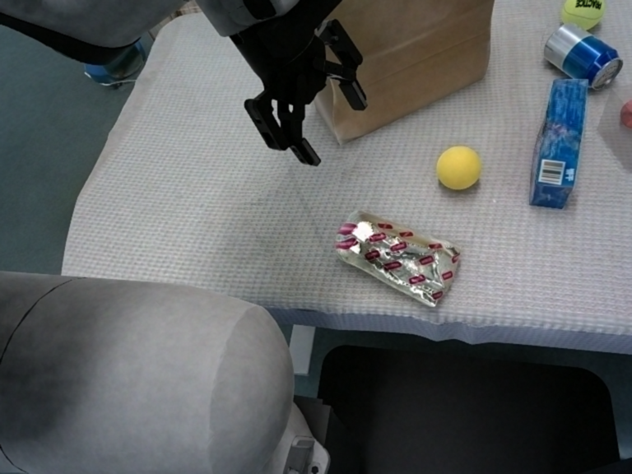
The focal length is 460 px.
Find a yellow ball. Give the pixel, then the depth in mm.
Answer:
(466, 169), 648 mm

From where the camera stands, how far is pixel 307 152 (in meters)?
0.51

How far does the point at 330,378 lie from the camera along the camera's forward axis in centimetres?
115.6

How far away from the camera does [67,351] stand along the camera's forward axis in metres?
0.22

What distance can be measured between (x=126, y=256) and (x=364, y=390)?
663 mm

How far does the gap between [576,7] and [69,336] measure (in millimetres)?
899

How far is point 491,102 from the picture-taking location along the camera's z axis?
0.77 metres

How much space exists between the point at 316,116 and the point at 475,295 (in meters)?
0.43

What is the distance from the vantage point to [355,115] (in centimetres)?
74.8

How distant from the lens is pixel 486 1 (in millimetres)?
676

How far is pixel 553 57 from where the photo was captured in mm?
757

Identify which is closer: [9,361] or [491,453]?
[9,361]

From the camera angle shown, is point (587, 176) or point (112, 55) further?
point (587, 176)

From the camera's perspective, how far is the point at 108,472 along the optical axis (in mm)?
209

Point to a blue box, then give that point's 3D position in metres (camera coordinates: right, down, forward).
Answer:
(561,146), at (0.342, -0.125, 0.641)

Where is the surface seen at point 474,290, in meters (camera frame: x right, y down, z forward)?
(0.209, 0.070, 0.608)

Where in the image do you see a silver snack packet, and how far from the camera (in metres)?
(426, 275), 0.589 metres

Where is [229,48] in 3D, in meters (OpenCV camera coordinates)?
(-0.188, -0.406, 0.996)

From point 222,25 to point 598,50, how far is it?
59.5cm

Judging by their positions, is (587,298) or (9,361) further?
(587,298)
